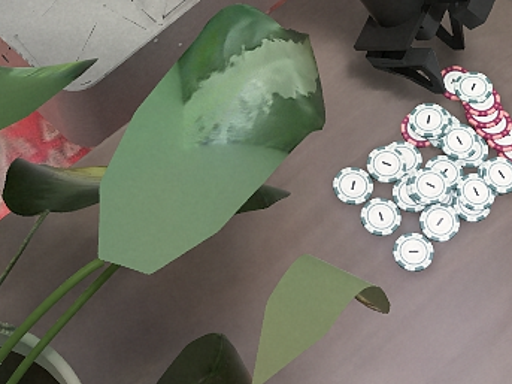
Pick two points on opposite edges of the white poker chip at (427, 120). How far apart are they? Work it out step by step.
Real span ≈ 3.9 cm
Opposite edges: (409, 120), (447, 120)
Apparent span = 447 - 409 = 38 px
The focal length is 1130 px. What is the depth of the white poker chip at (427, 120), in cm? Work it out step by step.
Depth = focal length · real span / apparent span = 1130 · 3.9 / 38 = 116.0 cm
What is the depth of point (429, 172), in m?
1.118
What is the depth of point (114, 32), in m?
1.693
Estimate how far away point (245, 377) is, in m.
0.797
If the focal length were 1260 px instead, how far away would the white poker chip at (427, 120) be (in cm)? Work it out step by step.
Depth = focal length · real span / apparent span = 1260 · 3.9 / 38 = 129.3 cm
